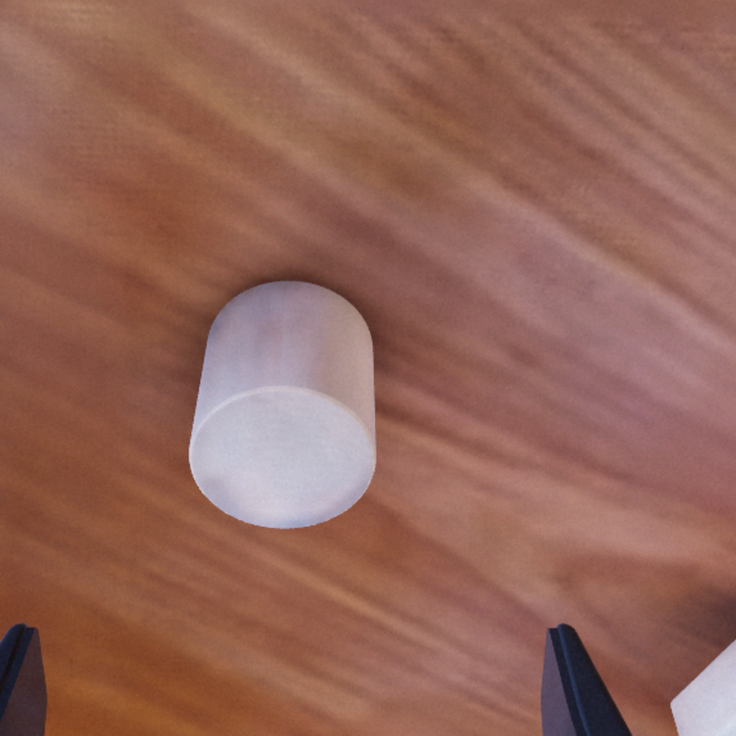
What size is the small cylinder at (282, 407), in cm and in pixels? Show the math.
Real span ≈ 4.1 cm
Endpoints: (282, 281), (282, 527)
Span in pixels = 527 - 281 = 246 px
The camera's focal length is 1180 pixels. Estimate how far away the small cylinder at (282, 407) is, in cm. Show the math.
Distance from the camera = focal length × real span / span in pixels = 1180 × 4.1 / 246 = 19.7 cm
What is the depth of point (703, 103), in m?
0.18
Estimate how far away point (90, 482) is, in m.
0.23
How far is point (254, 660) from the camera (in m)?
0.26
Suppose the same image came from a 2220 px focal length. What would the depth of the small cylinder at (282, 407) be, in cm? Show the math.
Distance from the camera = focal length × real span / span in pixels = 2220 × 4.1 / 246 = 37.0 cm
